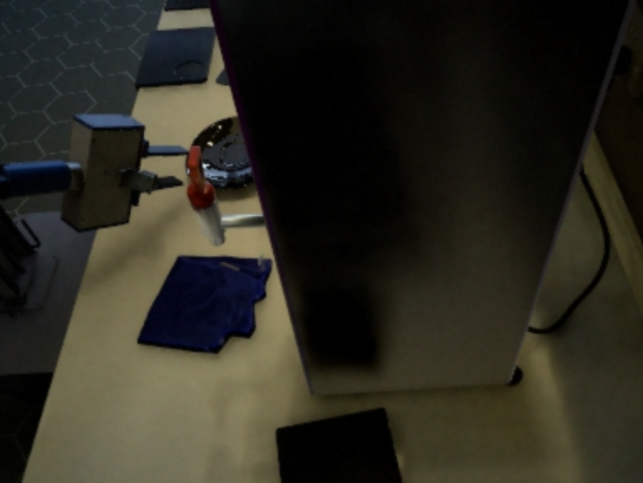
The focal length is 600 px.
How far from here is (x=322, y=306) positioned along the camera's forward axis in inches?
23.99

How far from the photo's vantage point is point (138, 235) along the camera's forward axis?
985mm

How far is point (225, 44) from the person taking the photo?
1.240ft

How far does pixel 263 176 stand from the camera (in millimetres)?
467

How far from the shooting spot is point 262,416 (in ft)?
2.525

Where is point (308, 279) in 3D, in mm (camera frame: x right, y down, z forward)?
(-12, 36, 573)

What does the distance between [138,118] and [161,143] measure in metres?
0.097

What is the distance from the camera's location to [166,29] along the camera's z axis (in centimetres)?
136.9

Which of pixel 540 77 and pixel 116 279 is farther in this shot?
pixel 116 279

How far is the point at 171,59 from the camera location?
4.172 ft

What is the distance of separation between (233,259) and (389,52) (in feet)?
1.937

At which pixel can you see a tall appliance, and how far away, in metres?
(429, 178), 0.470 metres

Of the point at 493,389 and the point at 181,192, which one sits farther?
the point at 181,192

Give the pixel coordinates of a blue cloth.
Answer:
[206,307]

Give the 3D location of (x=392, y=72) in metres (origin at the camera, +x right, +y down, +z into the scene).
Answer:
(0.047, -0.110, 0.394)

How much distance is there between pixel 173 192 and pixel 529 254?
670 millimetres

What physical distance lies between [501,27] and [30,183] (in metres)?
0.609

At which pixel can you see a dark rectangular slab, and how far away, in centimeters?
(171,62), 126.4 centimeters

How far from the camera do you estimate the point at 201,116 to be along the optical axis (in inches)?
45.76

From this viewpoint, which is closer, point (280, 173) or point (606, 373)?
point (280, 173)
